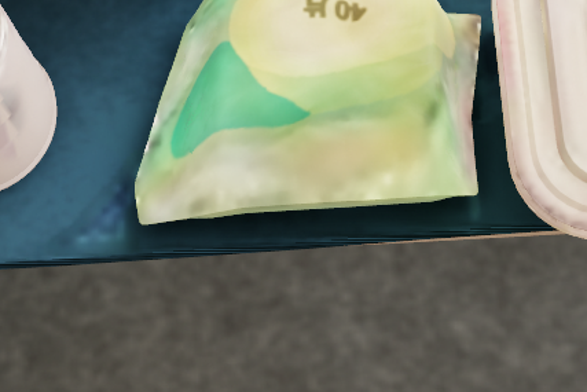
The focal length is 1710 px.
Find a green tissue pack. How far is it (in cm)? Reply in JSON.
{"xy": [311, 101], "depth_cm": 70.2}
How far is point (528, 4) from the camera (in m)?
0.692
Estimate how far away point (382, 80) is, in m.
0.702
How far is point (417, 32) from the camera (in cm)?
70.9
